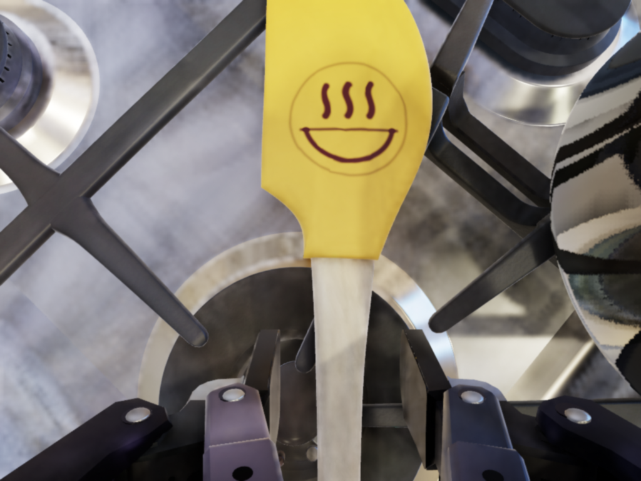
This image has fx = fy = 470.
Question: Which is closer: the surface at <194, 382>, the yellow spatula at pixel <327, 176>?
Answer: Depth-wise, of the surface at <194, 382> and the yellow spatula at pixel <327, 176>, the nearer is the yellow spatula at pixel <327, 176>.

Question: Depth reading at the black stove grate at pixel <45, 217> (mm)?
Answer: The black stove grate at pixel <45, 217> sits 170mm from the camera.

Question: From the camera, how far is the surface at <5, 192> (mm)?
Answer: Relative to the camera, the surface at <5, 192> sits at a depth of 248mm.

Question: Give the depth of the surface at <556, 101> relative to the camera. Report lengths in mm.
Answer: The surface at <556, 101> lies at roughly 253mm from the camera.

